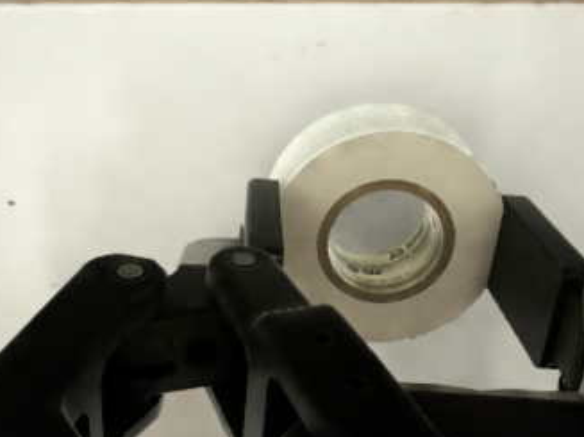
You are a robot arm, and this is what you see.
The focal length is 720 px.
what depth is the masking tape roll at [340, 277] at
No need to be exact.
17 cm

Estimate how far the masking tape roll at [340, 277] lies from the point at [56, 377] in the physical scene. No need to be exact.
9 cm

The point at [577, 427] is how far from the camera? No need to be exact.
9 cm

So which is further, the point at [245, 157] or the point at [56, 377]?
The point at [245, 157]

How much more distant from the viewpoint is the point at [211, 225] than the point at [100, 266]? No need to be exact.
11 cm

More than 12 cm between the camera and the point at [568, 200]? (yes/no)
Yes

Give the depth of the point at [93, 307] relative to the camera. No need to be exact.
10 cm

